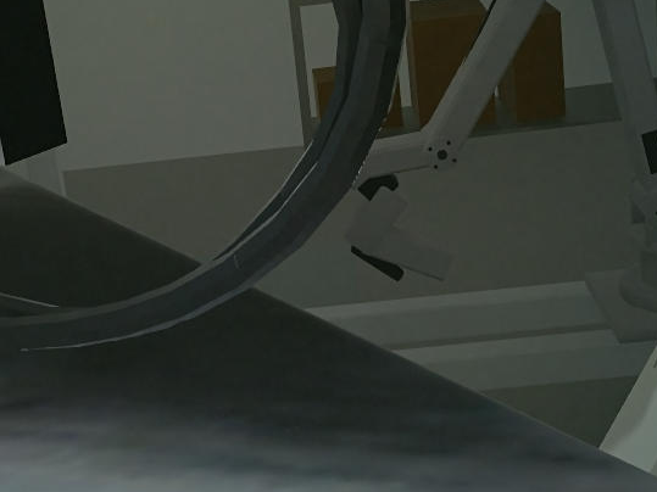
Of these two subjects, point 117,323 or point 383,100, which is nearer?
point 383,100

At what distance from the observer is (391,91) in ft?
0.537

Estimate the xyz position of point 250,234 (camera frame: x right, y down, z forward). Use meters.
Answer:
(-0.010, -0.001, 0.183)

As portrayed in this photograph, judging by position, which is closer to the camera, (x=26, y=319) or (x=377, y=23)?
(x=377, y=23)

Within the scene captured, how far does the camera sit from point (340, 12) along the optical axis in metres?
0.165

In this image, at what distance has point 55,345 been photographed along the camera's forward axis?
0.211 m

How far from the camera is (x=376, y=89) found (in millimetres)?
163

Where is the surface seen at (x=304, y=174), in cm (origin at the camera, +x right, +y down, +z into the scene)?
(-0.3, -0.9, 17.8)

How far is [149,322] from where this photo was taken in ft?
0.645

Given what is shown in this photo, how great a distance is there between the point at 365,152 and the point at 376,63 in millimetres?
12

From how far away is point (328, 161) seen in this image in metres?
0.169

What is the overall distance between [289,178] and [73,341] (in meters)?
0.047

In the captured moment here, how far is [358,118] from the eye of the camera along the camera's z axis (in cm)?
16.5

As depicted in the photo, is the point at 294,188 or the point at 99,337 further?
the point at 99,337

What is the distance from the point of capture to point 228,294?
7.35 inches

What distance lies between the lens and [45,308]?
21.9cm

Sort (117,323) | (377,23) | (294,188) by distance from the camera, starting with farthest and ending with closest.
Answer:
1. (117,323)
2. (294,188)
3. (377,23)

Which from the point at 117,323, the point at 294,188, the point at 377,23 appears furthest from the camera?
the point at 117,323

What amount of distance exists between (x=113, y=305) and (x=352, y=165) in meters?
0.050

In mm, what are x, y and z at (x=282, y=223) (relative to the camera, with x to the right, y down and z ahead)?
(-5, -3, 176)

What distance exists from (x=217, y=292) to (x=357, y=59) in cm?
4.0
